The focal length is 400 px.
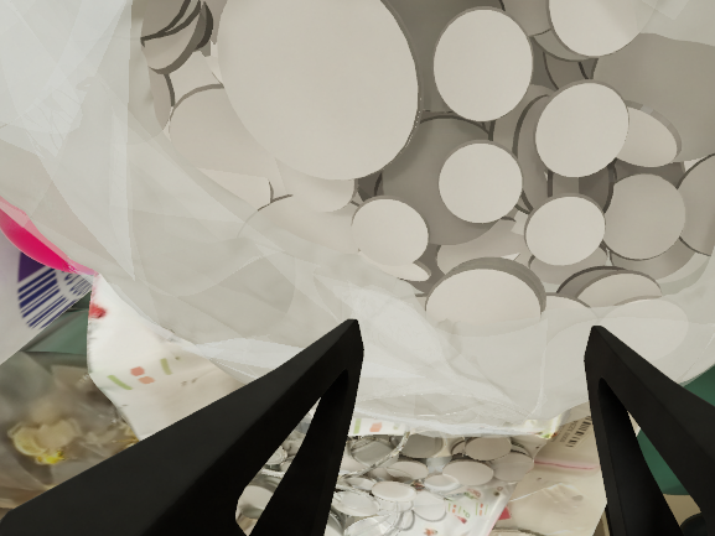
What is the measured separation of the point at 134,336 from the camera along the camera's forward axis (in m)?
0.18

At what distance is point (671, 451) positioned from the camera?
5.5cm

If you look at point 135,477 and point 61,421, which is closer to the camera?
point 135,477

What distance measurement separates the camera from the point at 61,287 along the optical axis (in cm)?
22.6

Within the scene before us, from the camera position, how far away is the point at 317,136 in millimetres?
138

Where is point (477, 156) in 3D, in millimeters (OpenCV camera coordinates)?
(43, -38, 127)

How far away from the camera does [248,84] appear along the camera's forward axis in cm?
13.6

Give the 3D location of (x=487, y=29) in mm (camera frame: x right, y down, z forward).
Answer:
(39, -67, 107)

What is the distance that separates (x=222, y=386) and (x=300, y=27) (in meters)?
0.21

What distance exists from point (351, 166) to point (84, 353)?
203 mm

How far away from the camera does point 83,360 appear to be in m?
0.27

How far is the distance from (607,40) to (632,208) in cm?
6.4

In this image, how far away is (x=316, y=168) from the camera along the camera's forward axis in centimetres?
14.5

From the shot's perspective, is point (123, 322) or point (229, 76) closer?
point (229, 76)

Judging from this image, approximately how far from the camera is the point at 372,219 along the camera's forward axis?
152mm

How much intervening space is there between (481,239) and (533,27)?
3.17 inches

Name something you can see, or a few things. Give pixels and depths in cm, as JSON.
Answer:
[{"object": "small off-white disc", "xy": [566, 129], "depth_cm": 11.3}]
